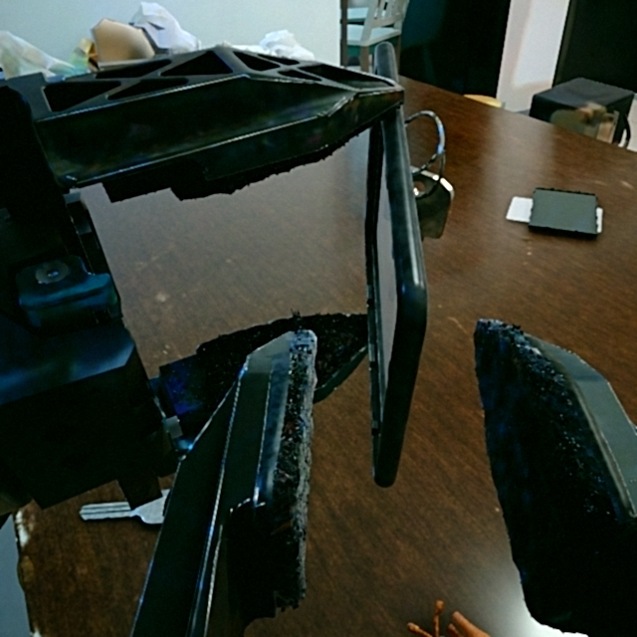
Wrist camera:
<question>Tell me the distance between the camera and the point at (367, 332). Use inches.</question>
<answer>6.9 inches.</answer>
<question>how much to nudge the hand left or right for the point at (5, 162)
Use inches.</question>
<answer>Left: 3.0 inches.</answer>
<question>Tell me the sideways offset of the point at (514, 312) relative to the end effector. Use inches.</question>
<answer>Right: 5.1 inches.</answer>
<question>how far ahead along the gripper direction is the black framed card holder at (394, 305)
Use inches.</question>
<answer>0.7 inches.</answer>
<question>What's the distance to the point at (514, 312) from the camera position? Use inches.</question>
<answer>17.2 inches.</answer>
<question>gripper axis vs the point at (367, 332): inside 2 inches?</question>
<answer>Yes.</answer>
